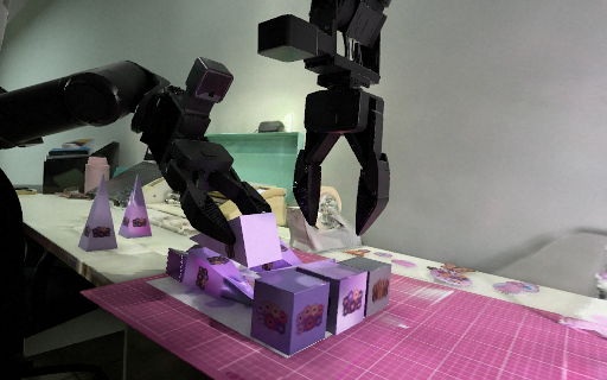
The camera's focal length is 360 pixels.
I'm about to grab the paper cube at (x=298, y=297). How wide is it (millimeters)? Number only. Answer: 81
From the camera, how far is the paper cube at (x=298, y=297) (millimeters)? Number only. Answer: 357
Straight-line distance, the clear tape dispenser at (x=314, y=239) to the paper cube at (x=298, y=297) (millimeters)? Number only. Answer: 469
